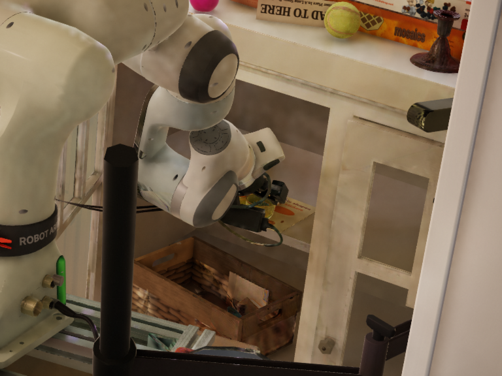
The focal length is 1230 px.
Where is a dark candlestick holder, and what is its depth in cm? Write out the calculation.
Position in the image: (440, 51)
Edge pixels: (432, 71), (445, 9)
Span in the image = √((445 - 432)² + (71 - 9)²) = 63 px
Actual span ≈ 11.1 cm
Depth = focal length · actual span / span in the image = 1230 · 11.1 / 63 = 216.7 cm
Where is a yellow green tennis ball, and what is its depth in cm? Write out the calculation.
Position in the image: (338, 14)
Edge pixels: (324, 20), (360, 20)
Span in the image = 360 - 324 = 36 px
Actual span ≈ 6.3 cm
Depth = focal length · actual span / span in the image = 1230 · 6.3 / 36 = 215.2 cm
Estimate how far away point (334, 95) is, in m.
2.118
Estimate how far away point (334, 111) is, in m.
2.127
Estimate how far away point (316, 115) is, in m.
2.639
